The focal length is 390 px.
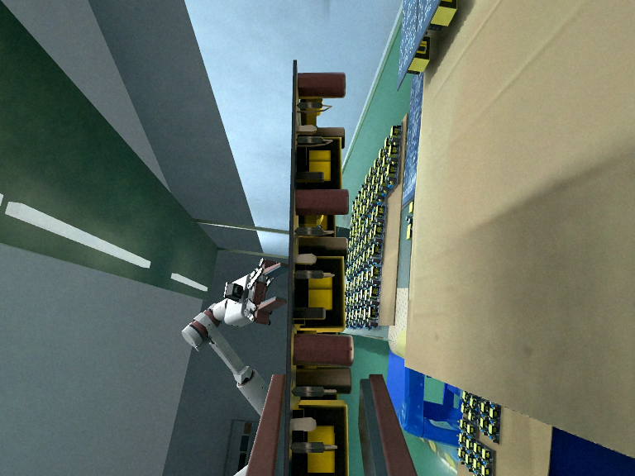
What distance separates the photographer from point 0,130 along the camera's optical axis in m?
1.147

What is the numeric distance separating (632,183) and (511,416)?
1.094 metres

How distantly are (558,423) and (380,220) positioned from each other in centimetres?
69.7

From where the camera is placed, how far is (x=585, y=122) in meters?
0.128

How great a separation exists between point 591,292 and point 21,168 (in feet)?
5.119

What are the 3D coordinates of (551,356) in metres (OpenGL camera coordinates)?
(0.079, -0.040, -0.129)

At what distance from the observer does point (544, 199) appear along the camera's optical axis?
0.144m

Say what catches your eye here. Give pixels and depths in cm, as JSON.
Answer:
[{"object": "circuit board panel", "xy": [436, 15], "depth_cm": 26.0}]

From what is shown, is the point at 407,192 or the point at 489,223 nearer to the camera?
the point at 489,223

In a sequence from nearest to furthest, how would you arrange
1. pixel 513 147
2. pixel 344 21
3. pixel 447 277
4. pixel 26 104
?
pixel 513 147 < pixel 447 277 < pixel 344 21 < pixel 26 104

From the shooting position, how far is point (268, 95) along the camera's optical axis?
1362mm

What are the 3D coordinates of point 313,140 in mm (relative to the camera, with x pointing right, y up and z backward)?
(-1, 30, -118)

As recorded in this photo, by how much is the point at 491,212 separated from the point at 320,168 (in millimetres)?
100

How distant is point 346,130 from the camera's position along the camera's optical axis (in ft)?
5.062

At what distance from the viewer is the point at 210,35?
3.611 feet

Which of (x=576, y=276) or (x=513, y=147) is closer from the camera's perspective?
(x=576, y=276)

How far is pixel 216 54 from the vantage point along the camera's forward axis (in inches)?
46.38

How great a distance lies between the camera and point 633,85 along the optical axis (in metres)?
0.111
